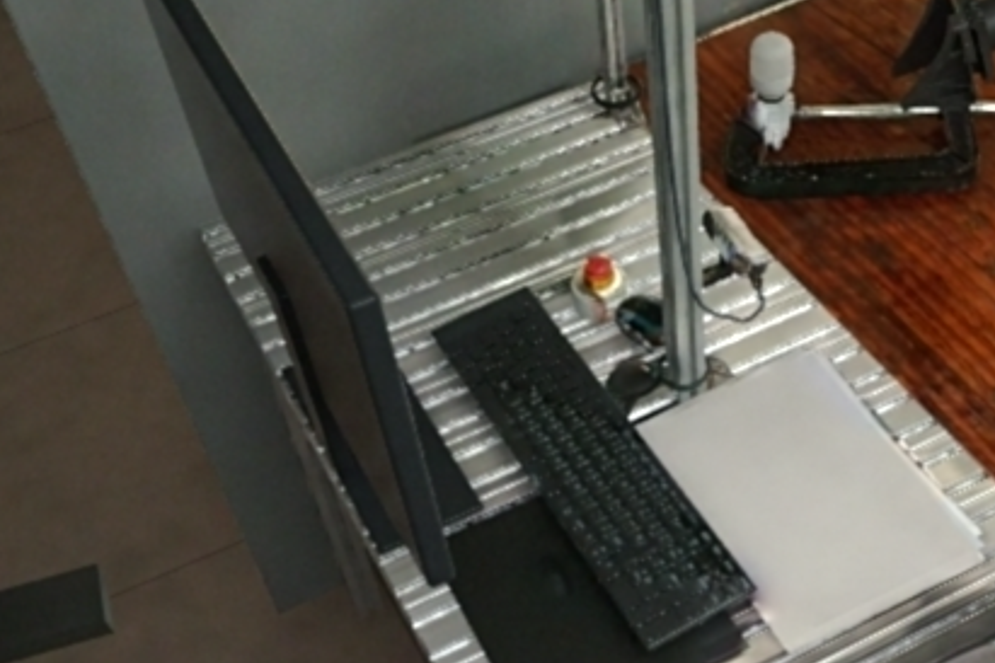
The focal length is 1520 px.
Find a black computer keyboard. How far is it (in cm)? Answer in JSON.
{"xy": [550, 414], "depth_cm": 148.8}
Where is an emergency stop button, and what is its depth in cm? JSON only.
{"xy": [604, 291], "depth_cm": 157.0}
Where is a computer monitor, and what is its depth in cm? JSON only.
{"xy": [318, 296], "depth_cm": 109.6}
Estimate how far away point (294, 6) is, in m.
1.595
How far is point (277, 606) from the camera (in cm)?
226.3
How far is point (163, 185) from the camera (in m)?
1.664
